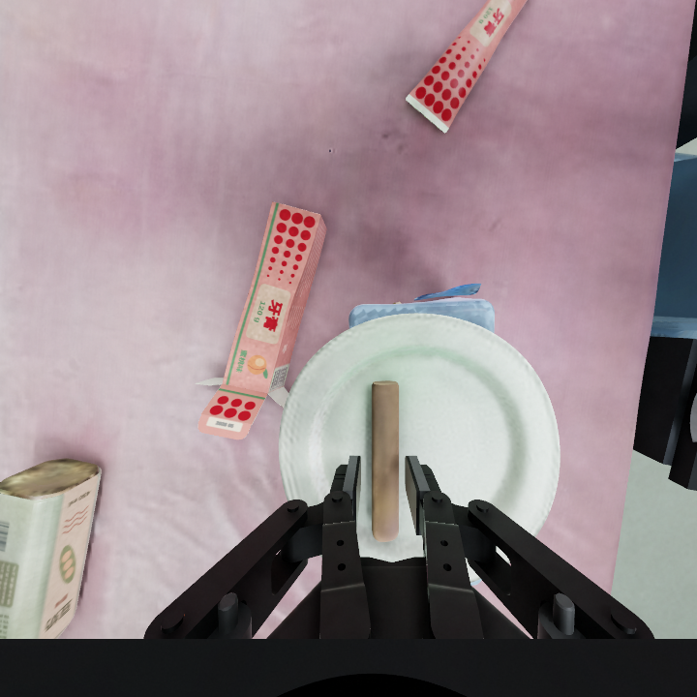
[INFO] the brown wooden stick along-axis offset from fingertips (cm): 1.2
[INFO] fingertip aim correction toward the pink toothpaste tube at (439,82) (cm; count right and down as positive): [5.9, -32.4]
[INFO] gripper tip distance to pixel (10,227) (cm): 45.0
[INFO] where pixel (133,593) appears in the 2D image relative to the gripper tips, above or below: below
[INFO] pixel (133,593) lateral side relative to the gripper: left
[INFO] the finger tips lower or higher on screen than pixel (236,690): higher
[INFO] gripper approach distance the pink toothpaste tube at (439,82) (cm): 12.0
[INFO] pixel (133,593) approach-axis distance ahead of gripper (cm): 13.0
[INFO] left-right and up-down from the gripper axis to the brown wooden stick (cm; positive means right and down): [0.5, -1.3]
